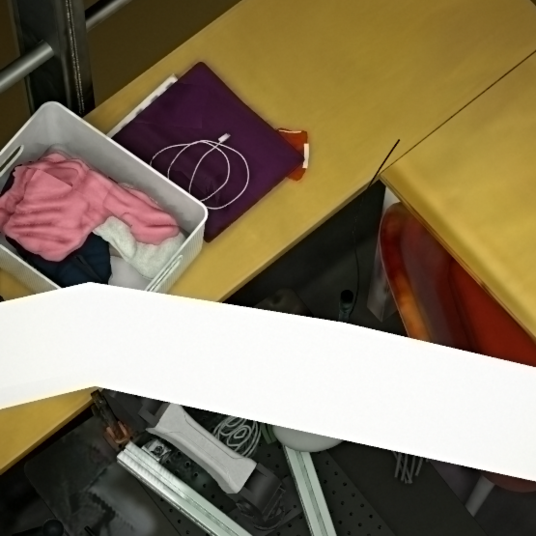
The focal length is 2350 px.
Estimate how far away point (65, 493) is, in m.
4.240
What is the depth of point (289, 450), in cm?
424.5
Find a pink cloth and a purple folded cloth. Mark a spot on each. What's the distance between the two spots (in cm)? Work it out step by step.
Pink cloth: pixel (36, 214), depth ≈ 428.6 cm
Purple folded cloth: pixel (183, 110), depth ≈ 454.9 cm
Offset in the image plane ≈ 32.3 cm
Depth offset = 454.9 - 428.6 = 26.3 cm
Straight-line distance = sqrt(offset in the image plane^2 + depth offset^2) = sqrt(32.3^2 + 26.3^2) = 41.7 cm
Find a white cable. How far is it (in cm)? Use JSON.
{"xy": [225, 135], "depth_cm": 452.6}
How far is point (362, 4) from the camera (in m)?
4.674
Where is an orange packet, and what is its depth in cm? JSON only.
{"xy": [302, 147], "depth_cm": 454.0}
